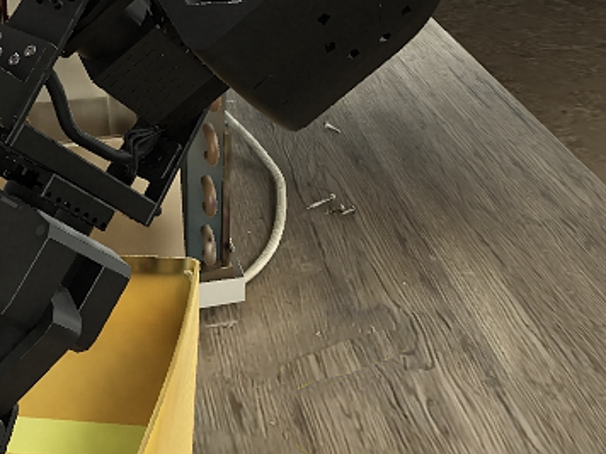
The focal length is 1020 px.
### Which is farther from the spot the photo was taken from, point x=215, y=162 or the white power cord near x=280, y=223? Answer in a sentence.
Checking point x=215, y=162 against the white power cord near x=280, y=223, the farther from the camera turns out to be the white power cord near x=280, y=223.

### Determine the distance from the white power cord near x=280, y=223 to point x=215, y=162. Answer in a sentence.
The real-world distance between the white power cord near x=280, y=223 and point x=215, y=162 is approximately 18.3 cm.

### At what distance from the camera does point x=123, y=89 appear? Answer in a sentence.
In camera coordinates, point x=123, y=89 has a depth of 44.6 cm.

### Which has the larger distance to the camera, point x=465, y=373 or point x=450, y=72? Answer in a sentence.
Out of point x=465, y=373 and point x=450, y=72, the one further from the camera is point x=450, y=72.

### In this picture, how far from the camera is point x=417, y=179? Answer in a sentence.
The camera is separated from point x=417, y=179 by 95.2 cm.

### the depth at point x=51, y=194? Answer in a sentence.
In this image, the depth of point x=51, y=194 is roughly 42.3 cm.

